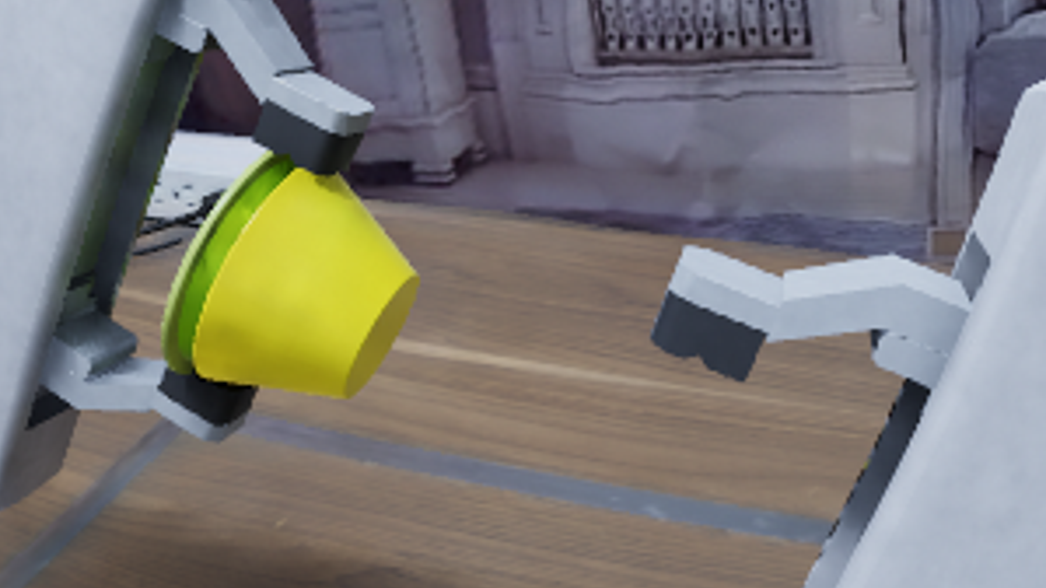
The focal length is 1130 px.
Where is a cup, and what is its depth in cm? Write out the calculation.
Location: (267, 180)
Opposite edges: (164, 362), (272, 150)
Size in pixels = sqrt((272 - 164)**2 + (362 - 150)**2) = 238 px
True size ~ 4.9 cm
Distance from the camera = focal length * true size / size in pixels = 1130 * 4.9 / 238 = 23.3 cm
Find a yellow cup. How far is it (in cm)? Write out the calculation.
Location: (285, 327)
Opposite edges: (267, 387), (360, 201)
Size in pixels = sqrt((360 - 267)**2 + (387 - 201)**2) = 208 px
True size ~ 4.3 cm
Distance from the camera = focal length * true size / size in pixels = 1130 * 4.3 / 208 = 23.4 cm
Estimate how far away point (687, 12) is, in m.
0.67
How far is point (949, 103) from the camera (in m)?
0.63
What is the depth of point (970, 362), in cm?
15.6
